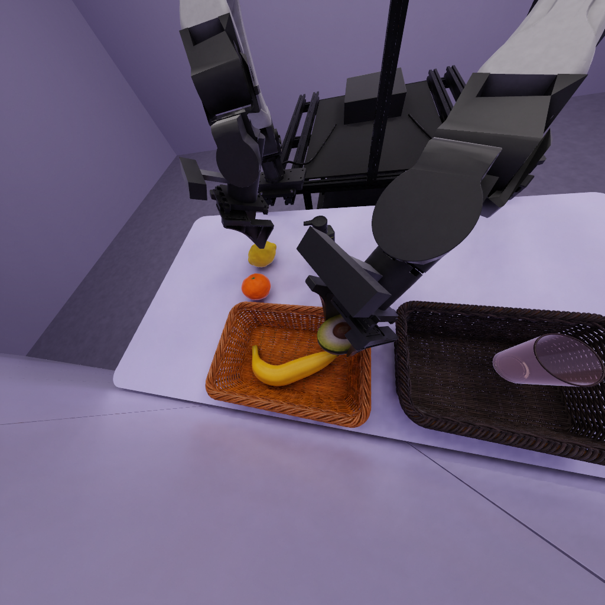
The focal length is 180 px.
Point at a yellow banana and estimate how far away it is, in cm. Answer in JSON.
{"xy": [266, 373], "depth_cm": 35.6}
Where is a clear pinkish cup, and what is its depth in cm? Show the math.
Location: (573, 360)
Edge pixels: (548, 385), (550, 333)
Apparent size = √((550 - 548)² + (385 - 333)²) = 52 px
True size ≈ 7.3 cm
Depth = focal length × true size / apparent size = 180 × 7.3 / 52 = 25.3 cm
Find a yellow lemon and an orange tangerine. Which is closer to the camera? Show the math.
Yellow lemon: at (264, 257), depth ≈ 49.3 cm
Orange tangerine: at (254, 287), depth ≈ 43.7 cm
Depths: 43.7 < 49.3
Answer: orange tangerine
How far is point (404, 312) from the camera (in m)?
0.311
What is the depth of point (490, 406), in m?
0.308
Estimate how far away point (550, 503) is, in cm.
16.5
